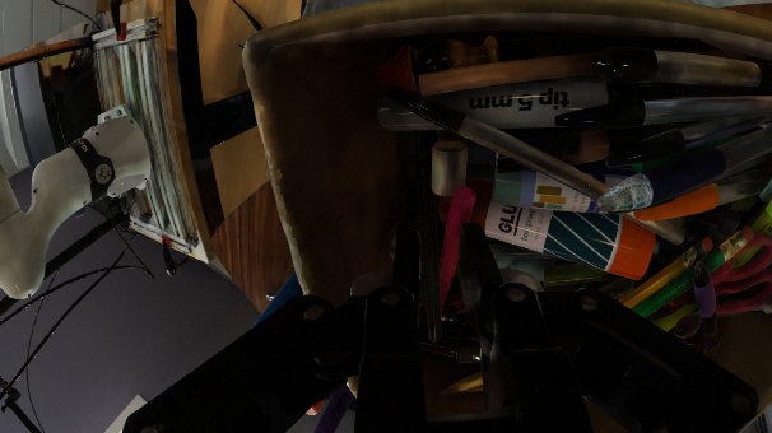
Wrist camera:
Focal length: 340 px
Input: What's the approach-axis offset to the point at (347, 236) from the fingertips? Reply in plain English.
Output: Only counting the approach direction, the point at (347, 236) is forward of the fingertip plane by 1.1 cm.
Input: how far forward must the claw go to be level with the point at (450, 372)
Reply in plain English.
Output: Along the gripper's pointing direction, the point at (450, 372) lies ahead of the fingertips by 2.4 cm.
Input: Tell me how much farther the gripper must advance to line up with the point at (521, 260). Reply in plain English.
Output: The remaining forward travel before the fingers are even with the point at (521, 260) is 3.6 cm.
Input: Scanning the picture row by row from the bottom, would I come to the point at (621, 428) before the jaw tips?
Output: Yes.
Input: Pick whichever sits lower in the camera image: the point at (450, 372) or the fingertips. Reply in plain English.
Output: In the camera image, the point at (450, 372) appears lower than the fingertips.
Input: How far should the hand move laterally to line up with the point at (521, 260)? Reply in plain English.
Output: For the fingers to line up with the point at (521, 260), the hand should shift 5.0 cm to the right.
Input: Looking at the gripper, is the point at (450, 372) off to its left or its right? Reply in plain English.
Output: To center on the point at (450, 372), the arm must translate right.
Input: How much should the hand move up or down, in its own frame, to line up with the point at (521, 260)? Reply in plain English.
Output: The TCP, moving up or down in the gripper's own frame to center on the point at (521, 260), needs to go 3.5 cm down.
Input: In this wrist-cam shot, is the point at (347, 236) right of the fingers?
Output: no
